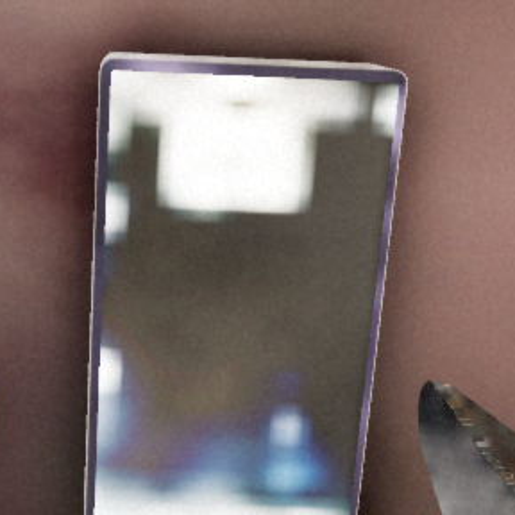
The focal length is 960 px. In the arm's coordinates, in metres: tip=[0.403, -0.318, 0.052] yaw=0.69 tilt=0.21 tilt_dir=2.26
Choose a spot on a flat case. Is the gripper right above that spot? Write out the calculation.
Flat case: at (253, 281)
Spot straight below the gripper: (174, 251)
Gap right in the picture ≈ 0.013 m
Gap up in the picture ≈ -0.006 m
Picture right, in the arm's axes = (cos(yaw), sin(yaw)) = (cos(0.69), sin(0.69)) = (0.771, 0.637)
Picture up, in the arm's axes = (-sin(yaw), cos(yaw)) = (-0.637, 0.771)
Move = gap right * picture right + gap up * picture up = 0.013 * (0.771, 0.637) + (-0.006) * (-0.637, 0.771) = (0.014, 0.004) m
New position = tip + move = (0.403, -0.318) + (0.014, 0.004) = (0.417, -0.314) m
Length of the move = sqrt(0.014^2 + 0.004^2) = 0.015 m
Lined up (within 0.02 m)? 0.015 < 0.02, so yes
